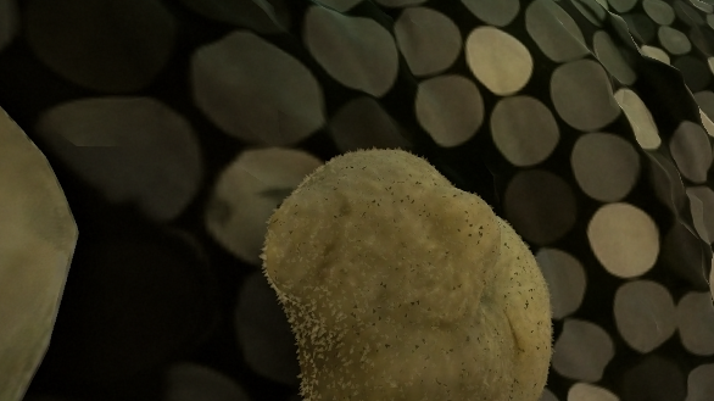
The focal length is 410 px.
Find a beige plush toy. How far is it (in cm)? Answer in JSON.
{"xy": [390, 250], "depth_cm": 11.7}
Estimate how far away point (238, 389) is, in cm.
16.8
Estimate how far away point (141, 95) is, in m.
0.161
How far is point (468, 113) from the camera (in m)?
0.223
